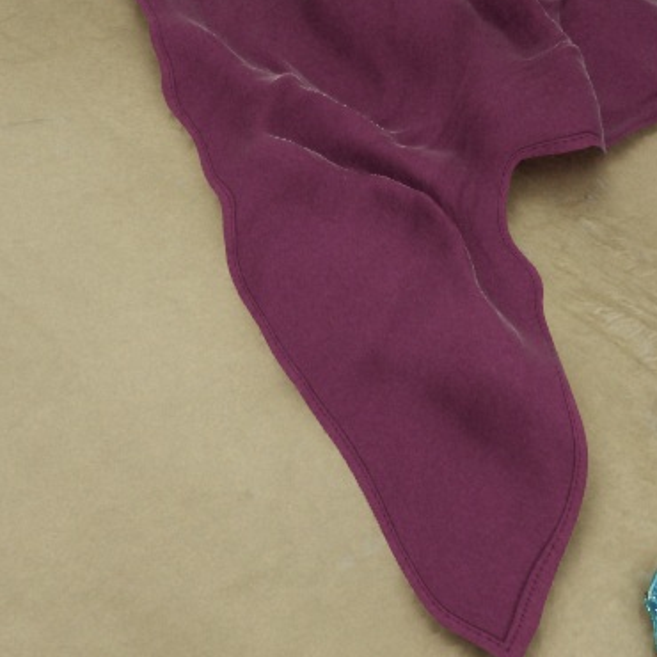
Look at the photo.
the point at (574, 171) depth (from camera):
0.323 m
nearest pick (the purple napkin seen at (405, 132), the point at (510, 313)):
the point at (510, 313)
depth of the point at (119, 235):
0.269 m
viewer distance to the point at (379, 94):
0.329 m
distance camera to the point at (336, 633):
0.208 m
